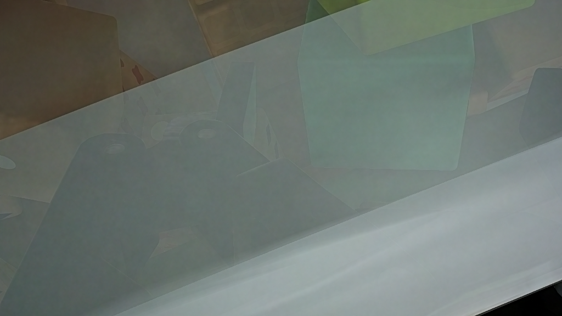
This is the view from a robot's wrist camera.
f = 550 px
**Question:** What's the range from the camera to the spot at pixel [491, 312]?
**Answer:** about 8.2 cm

**Question:** What's the range from the camera to the spot at pixel [522, 304]?
**Answer:** about 8.3 cm

**Question:** What's the range from the camera to the spot at pixel [526, 306]?
**Answer:** about 8.1 cm

**Question:** What's the range from the camera to the spot at pixel [500, 315]?
**Answer:** about 8.1 cm

